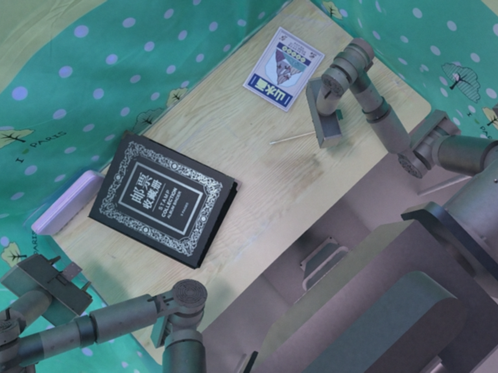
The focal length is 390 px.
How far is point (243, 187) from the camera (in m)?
1.069
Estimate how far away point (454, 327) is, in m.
0.296
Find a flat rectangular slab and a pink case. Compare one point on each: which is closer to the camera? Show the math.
Flat rectangular slab: pixel (293, 67), depth: about 110.8 cm
Pink case: pixel (43, 223), depth: about 98.3 cm
Depths: 98.3 < 110.8
Answer: pink case
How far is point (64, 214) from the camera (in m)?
1.020
